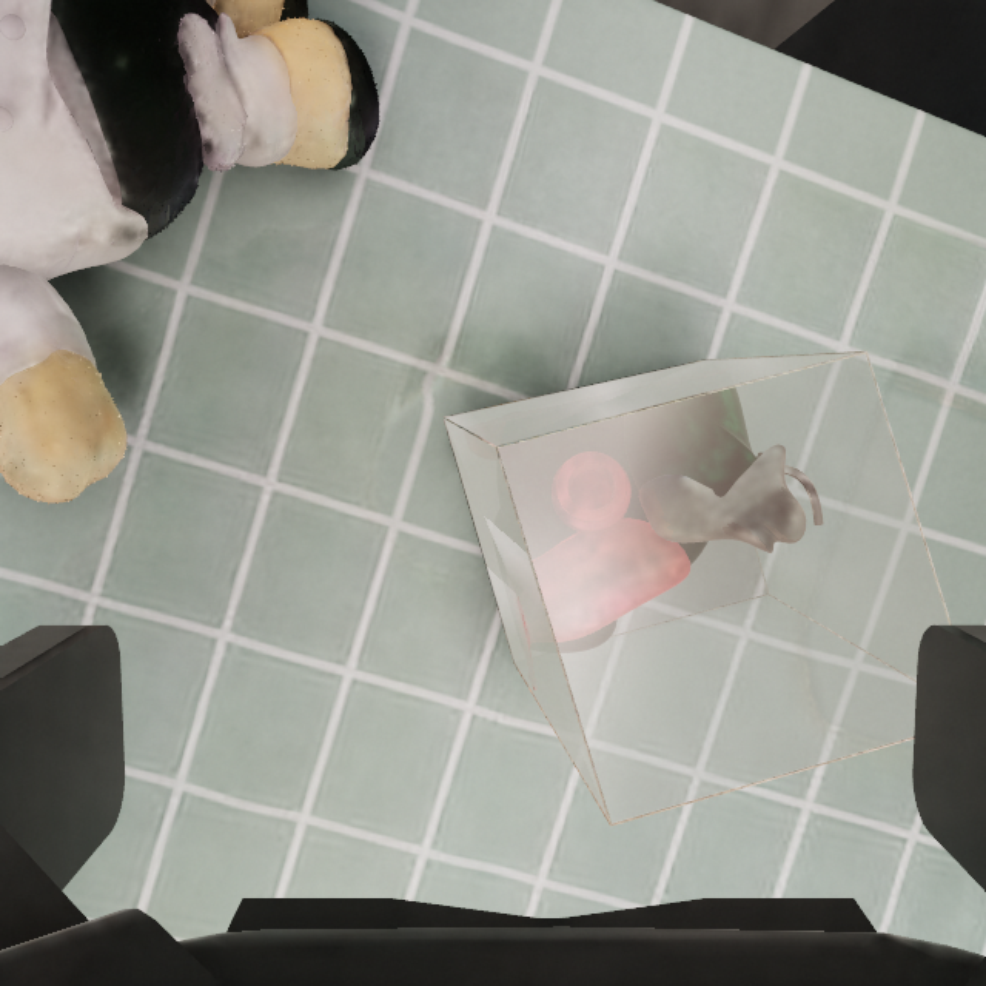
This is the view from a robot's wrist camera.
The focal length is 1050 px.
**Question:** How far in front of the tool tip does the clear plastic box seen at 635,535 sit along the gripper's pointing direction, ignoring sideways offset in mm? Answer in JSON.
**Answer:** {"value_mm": 93}

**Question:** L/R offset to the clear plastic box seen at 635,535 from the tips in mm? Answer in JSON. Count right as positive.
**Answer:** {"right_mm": 26}

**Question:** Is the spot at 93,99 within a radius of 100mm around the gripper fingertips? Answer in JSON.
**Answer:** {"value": false}

